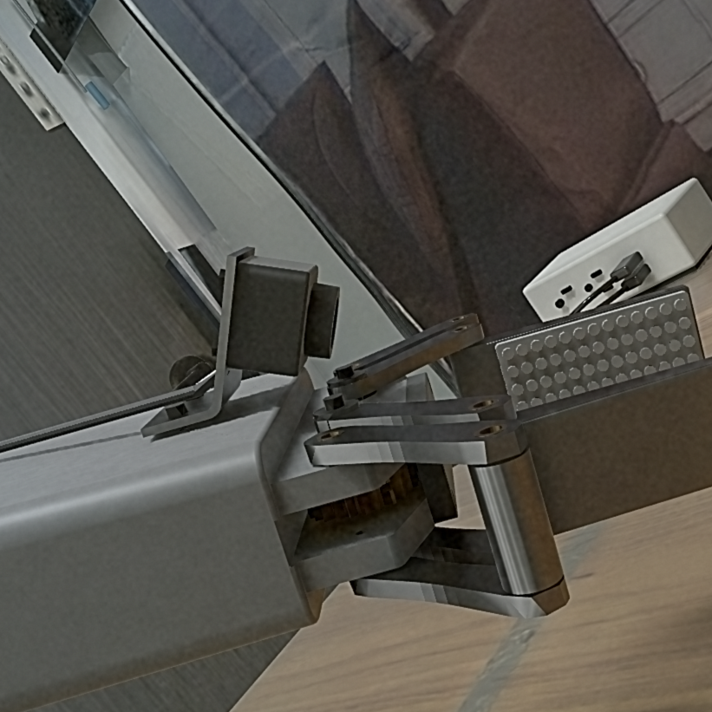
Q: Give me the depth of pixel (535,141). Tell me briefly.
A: Measured from the camera, pixel (535,141) is 836 mm away.
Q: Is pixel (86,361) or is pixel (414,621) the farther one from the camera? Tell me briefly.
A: For pixel (86,361) versus pixel (414,621), the deeper object is pixel (86,361).
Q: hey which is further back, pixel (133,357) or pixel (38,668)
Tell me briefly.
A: Seen from the camera, of pixel (133,357) and pixel (38,668) the further one is pixel (133,357).
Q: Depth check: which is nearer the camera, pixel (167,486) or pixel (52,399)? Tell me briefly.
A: Of the two, pixel (167,486) and pixel (52,399), the one nearest the camera is pixel (167,486).
